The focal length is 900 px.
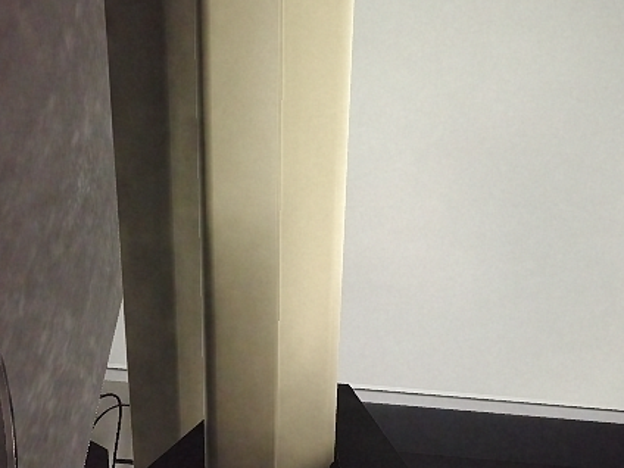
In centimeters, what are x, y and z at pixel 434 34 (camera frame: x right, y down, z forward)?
(10.4, -16.8, 75.9)

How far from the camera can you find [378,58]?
2.607 feet

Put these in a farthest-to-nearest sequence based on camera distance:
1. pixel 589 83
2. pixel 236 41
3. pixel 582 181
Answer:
1. pixel 582 181
2. pixel 589 83
3. pixel 236 41

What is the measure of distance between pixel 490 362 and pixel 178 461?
1363 mm

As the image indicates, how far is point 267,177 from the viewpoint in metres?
0.07

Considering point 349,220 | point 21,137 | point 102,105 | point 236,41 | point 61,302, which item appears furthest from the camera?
point 349,220

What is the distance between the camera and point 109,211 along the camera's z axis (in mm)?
665

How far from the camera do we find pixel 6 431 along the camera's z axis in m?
0.32

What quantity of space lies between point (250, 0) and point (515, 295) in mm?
1158

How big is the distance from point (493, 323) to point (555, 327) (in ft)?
0.29

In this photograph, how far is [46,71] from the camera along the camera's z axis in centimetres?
53.5

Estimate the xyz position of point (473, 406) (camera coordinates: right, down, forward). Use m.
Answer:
(0.289, 0.311, 1.604)

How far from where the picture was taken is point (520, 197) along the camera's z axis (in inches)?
38.28

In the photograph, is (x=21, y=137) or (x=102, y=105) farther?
(x=102, y=105)

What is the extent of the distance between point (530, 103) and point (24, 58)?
48.3cm

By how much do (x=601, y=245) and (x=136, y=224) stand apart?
0.89 meters

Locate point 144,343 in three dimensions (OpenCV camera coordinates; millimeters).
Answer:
(-48, 31, 261)

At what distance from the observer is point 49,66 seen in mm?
538

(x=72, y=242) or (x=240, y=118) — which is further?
(x=72, y=242)

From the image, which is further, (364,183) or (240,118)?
(364,183)

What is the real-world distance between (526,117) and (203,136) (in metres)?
0.81

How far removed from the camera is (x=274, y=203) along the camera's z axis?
0.07 m

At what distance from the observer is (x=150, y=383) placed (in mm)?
265
